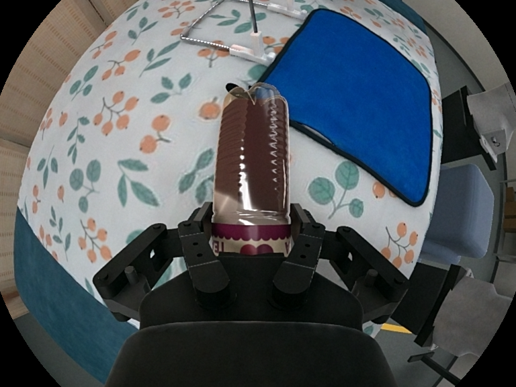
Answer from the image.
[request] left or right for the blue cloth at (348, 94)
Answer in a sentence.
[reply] That's right.
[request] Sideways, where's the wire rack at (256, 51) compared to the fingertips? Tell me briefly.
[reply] Something like 6 millimetres right.
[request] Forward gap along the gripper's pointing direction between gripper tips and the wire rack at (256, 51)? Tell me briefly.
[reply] Approx. 94 millimetres.
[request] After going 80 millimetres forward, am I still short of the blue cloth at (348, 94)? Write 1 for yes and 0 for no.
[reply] 1
